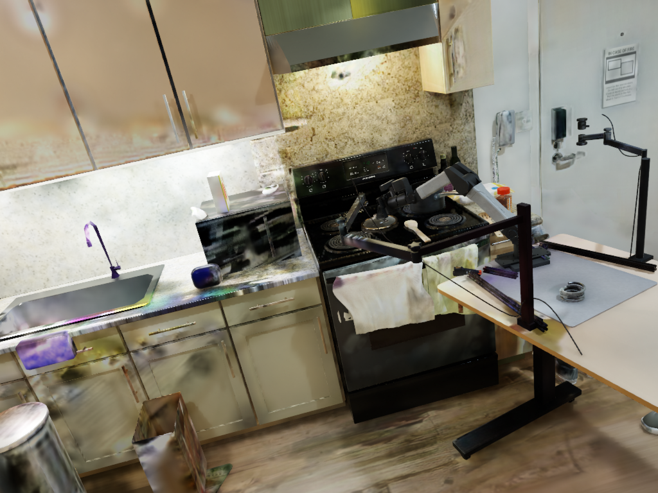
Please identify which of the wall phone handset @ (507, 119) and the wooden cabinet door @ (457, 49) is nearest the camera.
The wooden cabinet door

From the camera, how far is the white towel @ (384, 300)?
1.99 m

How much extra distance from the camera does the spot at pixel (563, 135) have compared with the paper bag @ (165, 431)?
0.45 m

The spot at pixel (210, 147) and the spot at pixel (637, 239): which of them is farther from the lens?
The spot at pixel (210, 147)

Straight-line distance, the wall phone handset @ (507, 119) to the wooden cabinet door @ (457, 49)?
0.60 m

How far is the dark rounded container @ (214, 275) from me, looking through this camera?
2.06 m

